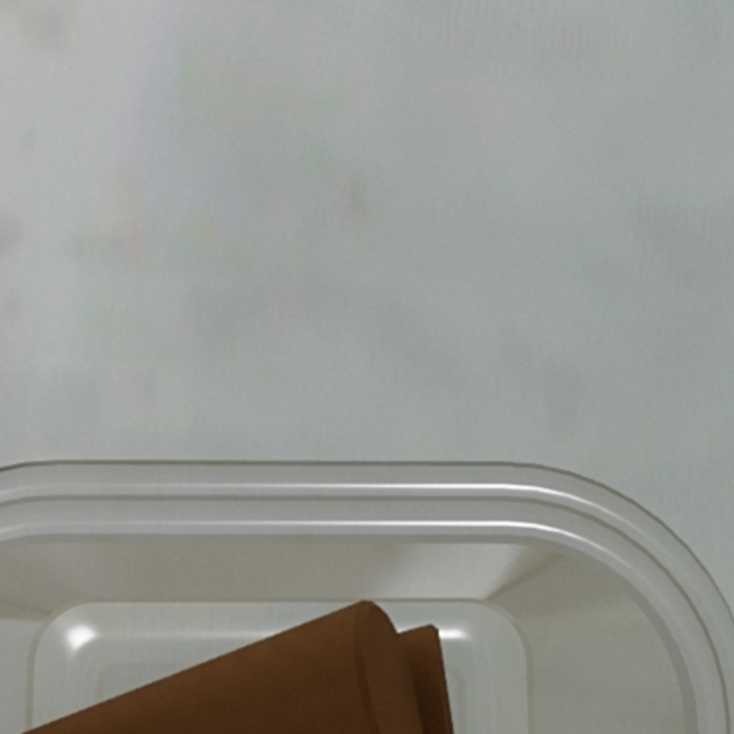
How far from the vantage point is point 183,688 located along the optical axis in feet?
0.38

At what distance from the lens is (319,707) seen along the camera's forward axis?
0.11 metres

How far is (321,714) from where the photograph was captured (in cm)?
10.7

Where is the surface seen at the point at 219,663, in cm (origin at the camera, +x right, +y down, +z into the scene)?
(-1.4, 2.8, 11.5)

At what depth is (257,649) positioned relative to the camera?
114mm

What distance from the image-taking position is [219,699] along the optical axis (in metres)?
0.11

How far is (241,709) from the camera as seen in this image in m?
0.11

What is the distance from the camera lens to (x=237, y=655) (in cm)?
11.5

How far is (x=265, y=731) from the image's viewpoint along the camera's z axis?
0.358ft

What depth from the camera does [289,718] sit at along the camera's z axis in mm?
108
